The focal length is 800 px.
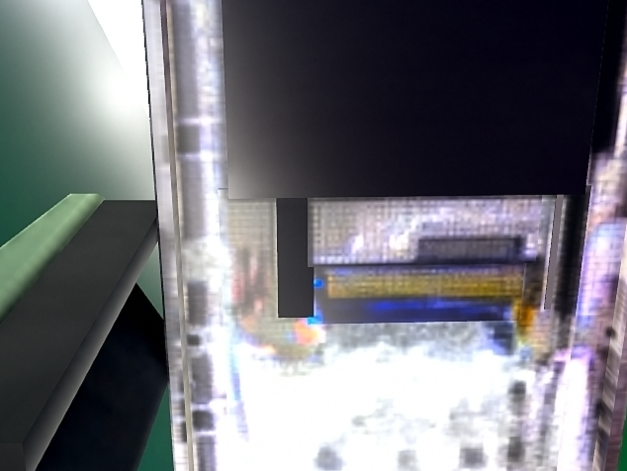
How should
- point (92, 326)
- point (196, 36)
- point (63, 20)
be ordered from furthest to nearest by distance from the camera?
point (63, 20) > point (196, 36) > point (92, 326)

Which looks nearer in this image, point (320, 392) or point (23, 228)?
point (320, 392)

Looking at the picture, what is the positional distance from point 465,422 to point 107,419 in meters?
0.048

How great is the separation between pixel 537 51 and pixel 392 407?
0.155ft

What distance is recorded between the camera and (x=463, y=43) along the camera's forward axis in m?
0.086

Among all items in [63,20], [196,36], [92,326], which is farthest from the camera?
[63,20]

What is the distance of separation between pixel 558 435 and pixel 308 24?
0.205ft

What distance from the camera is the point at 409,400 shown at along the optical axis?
0.103 metres

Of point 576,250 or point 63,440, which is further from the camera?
point 576,250

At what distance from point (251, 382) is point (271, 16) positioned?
45 mm

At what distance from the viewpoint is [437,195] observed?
9.2cm

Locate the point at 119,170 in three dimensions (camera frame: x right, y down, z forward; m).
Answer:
(-0.041, -0.014, 0.168)

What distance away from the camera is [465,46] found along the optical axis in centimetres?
8.6

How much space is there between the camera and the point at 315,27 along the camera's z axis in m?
0.085

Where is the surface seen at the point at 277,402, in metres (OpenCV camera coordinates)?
(-0.005, 0.021, 0.102)

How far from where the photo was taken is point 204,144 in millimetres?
90

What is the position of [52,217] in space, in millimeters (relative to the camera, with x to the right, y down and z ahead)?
(-28, -2, 88)

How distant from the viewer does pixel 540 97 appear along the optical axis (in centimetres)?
8.9

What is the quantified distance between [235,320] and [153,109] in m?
0.028

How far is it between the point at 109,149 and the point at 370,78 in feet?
0.304

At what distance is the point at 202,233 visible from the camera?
9.4 cm

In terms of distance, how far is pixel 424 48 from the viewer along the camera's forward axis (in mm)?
86
